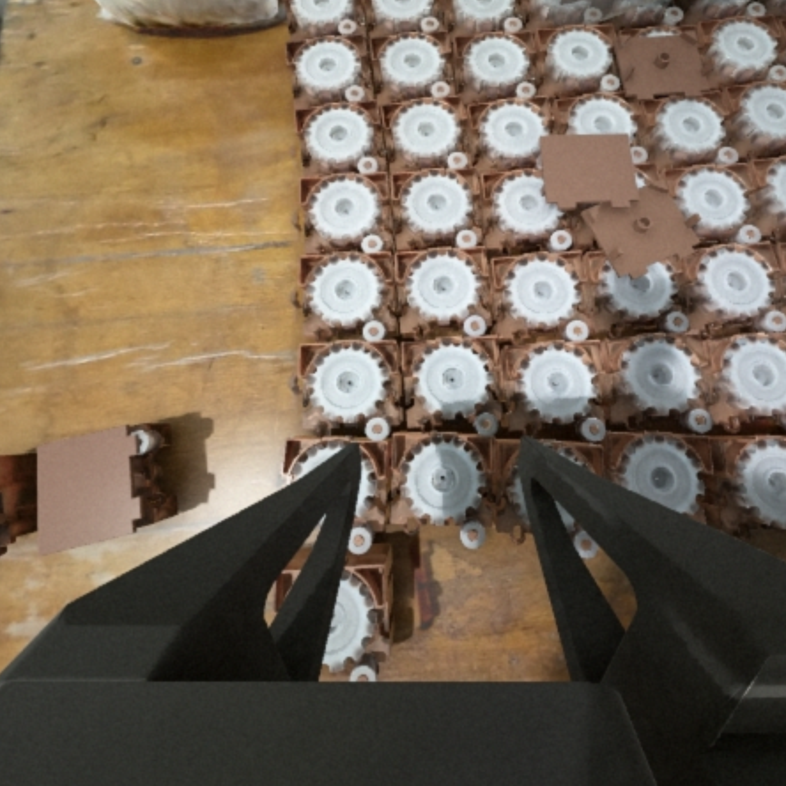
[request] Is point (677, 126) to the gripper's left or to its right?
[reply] My answer: right.
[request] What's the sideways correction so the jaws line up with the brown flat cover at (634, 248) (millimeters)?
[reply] That's 121 millimeters right.
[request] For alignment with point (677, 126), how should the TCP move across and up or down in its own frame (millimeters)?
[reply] It's 164 millimeters right and 139 millimeters up.
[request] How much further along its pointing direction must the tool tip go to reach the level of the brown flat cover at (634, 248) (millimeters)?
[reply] 109 millimeters in the pointing direction.
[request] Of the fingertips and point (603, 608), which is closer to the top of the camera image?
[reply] The fingertips are nearer the top of the camera image than point (603, 608).
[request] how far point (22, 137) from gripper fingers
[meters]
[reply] 0.405 meters.
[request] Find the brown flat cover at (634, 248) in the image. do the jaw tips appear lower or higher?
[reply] The jaw tips are lower in the image.
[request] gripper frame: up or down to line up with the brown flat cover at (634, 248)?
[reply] Go up.
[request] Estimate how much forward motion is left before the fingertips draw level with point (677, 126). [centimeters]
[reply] 16.6 centimeters in the pointing direction.
